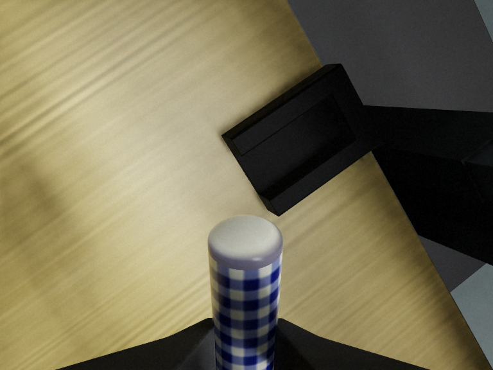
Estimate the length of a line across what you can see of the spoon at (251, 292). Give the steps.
True size: about 1.4 cm
Edge pixels: (210, 292), (279, 292)
Apparent size = 279 - 210 = 69 px
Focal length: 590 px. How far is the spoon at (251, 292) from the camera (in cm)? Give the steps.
Depth = focal length * true size / apparent size = 590 * 1.4 / 69 = 12.0 cm
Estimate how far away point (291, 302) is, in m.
0.36
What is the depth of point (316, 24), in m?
0.86
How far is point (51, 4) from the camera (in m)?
0.30
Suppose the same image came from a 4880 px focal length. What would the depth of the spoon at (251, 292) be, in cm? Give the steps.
Depth = focal length * true size / apparent size = 4880 * 1.4 / 69 = 99.0 cm
